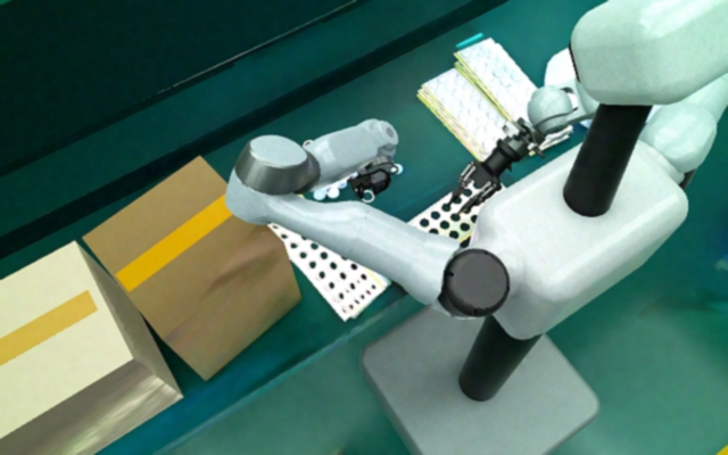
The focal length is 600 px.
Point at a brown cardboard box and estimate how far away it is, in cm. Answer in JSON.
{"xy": [197, 304], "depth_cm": 106.9}
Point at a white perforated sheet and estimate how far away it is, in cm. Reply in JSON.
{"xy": [294, 256], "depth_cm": 143.5}
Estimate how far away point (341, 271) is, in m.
1.413
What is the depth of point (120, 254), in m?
1.120
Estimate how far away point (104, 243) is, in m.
1.131
